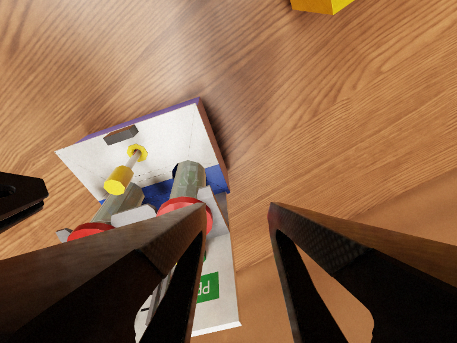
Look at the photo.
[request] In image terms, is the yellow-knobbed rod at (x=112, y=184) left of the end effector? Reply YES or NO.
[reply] YES
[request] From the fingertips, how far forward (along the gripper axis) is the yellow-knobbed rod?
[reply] Approximately 7.7 cm.
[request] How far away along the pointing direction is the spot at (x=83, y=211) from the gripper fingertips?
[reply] 22.2 cm forward.
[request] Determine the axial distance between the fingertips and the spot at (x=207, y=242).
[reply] Approximately 8.7 cm.
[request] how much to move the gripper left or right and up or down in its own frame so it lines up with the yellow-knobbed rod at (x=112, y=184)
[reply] Go 10.7 cm left and 1.5 cm down.
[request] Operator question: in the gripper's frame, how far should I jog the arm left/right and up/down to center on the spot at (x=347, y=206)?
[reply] Go 23.9 cm right and 14.1 cm down.
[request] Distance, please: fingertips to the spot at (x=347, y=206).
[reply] Roughly 38.4 cm.
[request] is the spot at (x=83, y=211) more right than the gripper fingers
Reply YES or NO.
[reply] NO
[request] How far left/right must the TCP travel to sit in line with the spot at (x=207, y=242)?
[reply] Roughly 2.5 cm left for the spot at (x=207, y=242).
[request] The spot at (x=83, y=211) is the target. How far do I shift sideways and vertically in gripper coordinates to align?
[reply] Go 26.5 cm left and 12.7 cm down.
